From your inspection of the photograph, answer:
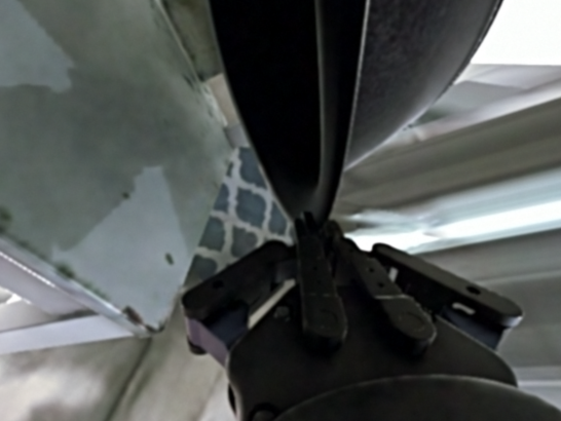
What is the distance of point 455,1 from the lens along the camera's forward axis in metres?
0.087

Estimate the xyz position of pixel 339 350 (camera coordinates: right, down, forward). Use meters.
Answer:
(0.018, 0.042, 0.071)

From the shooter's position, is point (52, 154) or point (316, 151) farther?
point (316, 151)

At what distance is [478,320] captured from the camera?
0.297 ft

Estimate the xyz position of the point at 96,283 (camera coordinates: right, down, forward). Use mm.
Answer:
(-92, 37, 115)

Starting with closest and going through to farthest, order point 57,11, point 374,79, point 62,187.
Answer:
1. point 374,79
2. point 62,187
3. point 57,11

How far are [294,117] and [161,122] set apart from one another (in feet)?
0.421

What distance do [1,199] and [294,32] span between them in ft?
0.738

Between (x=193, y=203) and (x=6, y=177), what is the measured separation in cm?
12.5

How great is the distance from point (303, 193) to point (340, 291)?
122 mm

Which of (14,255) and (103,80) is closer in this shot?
(14,255)

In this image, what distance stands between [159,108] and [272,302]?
1.408 ft

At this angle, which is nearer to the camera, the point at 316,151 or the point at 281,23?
the point at 281,23

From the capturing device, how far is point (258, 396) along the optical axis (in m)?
0.058

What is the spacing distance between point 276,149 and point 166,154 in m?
0.114

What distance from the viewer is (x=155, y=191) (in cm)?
17.3

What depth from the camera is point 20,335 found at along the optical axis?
156 mm

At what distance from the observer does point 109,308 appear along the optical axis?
0.390ft

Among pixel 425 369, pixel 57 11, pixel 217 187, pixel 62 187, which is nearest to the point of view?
pixel 425 369

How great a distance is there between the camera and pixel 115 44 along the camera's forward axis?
0.576ft

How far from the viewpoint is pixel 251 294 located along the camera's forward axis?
0.103 meters

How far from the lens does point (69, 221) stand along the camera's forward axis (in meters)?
0.112

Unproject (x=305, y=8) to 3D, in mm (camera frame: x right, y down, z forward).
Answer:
(20, -159, 200)
